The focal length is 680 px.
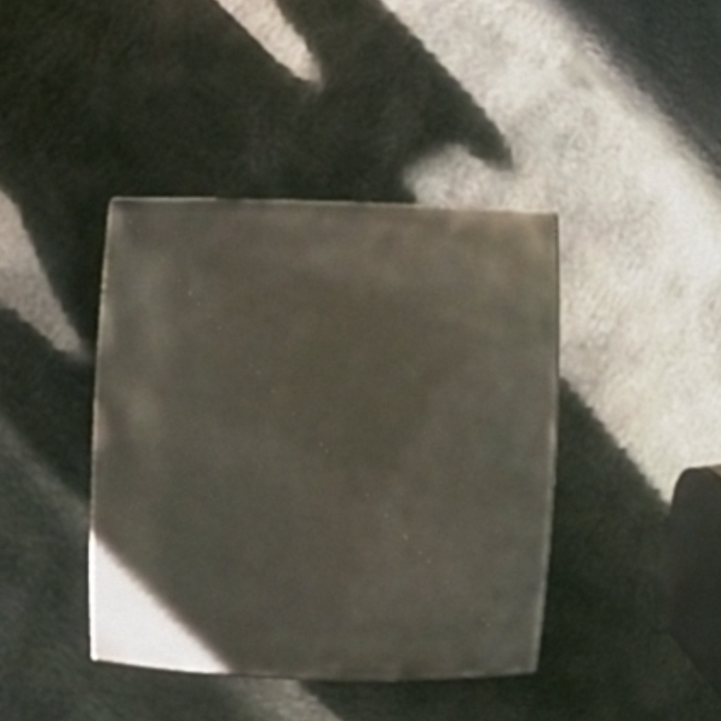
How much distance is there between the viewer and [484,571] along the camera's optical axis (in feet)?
0.311

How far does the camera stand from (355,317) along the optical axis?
92 millimetres

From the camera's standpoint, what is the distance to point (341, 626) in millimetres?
93

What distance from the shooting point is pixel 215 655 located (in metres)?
0.091

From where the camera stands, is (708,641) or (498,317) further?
(498,317)

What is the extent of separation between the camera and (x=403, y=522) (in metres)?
0.093

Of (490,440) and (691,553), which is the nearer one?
(691,553)

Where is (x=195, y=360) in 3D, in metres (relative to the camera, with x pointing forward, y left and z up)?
(0.090, 0.022, 0.000)

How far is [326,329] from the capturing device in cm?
9.2

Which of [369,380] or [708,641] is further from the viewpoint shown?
[369,380]

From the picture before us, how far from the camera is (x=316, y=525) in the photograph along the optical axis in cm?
9.2

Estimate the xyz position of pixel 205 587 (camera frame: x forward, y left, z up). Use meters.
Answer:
(0.091, 0.021, -0.032)

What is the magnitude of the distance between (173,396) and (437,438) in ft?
0.120

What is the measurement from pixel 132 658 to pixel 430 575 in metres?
0.045

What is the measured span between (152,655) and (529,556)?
0.056 meters

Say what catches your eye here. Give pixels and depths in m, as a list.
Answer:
- white cube (271, 519): 0.092 m

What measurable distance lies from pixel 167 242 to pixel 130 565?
0.150ft

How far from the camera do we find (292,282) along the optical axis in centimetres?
9.1
